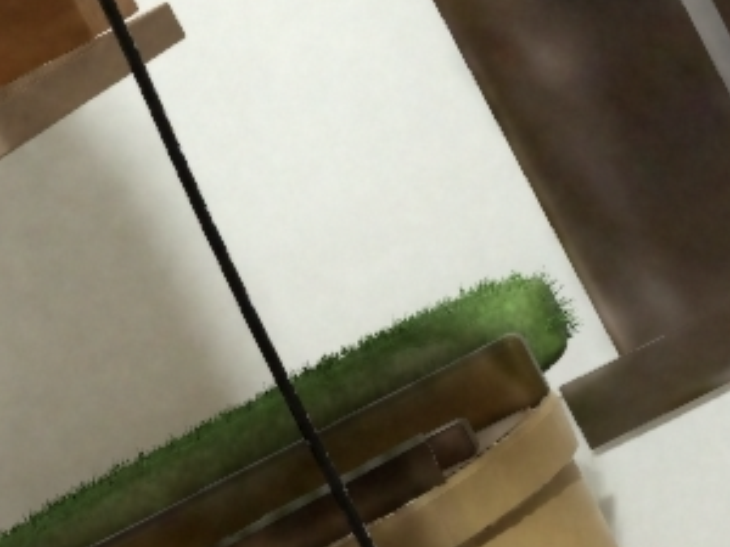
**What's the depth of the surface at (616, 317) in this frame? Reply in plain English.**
It's about 8 feet away.

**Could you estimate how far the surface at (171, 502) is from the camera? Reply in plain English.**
Depth: 7 feet.

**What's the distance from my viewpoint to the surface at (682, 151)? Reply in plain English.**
Somewhere near 8 feet.

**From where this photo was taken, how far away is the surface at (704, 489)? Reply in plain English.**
About 8 feet from the camera.

